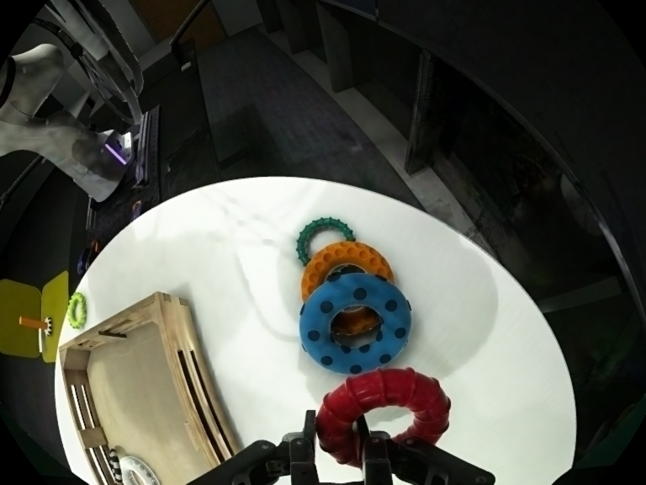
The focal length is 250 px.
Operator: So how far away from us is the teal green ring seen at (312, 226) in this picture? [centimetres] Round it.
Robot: 27 cm
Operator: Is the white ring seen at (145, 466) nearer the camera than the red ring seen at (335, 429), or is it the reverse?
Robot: The red ring
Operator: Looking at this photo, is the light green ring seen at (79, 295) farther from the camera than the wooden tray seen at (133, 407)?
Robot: Yes
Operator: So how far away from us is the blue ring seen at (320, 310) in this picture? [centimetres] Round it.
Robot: 19 cm
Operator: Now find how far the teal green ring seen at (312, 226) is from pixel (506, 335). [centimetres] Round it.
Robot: 24 cm
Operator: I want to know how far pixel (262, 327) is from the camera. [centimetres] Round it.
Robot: 25 cm
